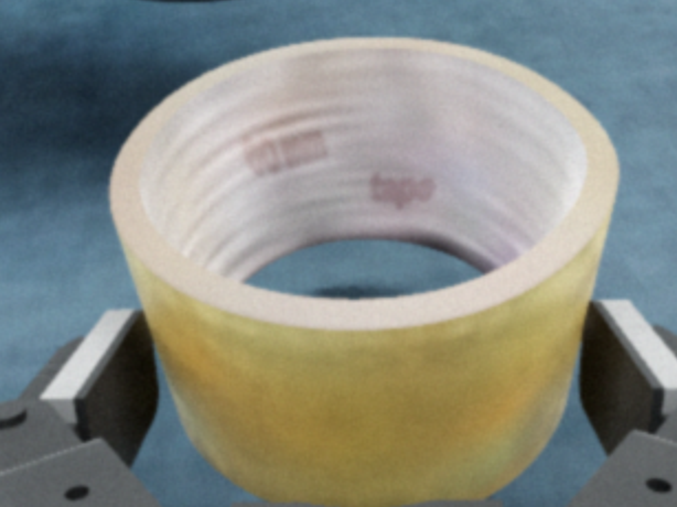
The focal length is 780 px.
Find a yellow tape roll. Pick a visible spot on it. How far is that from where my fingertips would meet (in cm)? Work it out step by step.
Where the fingertips would meet: pixel (365, 341), depth ≈ 15.5 cm
Yellow tape roll: pixel (353, 126), depth ≈ 18.3 cm
Forward = object depth - fingertip depth = 18.3 - 15.5 = 2.8 cm
Right of the fingertips ≈ -0.2 cm
Down from the fingertips ≈ -4.8 cm
Distance = √(forward² + right² + down²) = √(2.8² + (-0.2)² + (-4.8)²) = 5.6 cm
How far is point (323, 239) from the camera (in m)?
0.209
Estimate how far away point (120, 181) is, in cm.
13.7
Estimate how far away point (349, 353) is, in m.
0.115
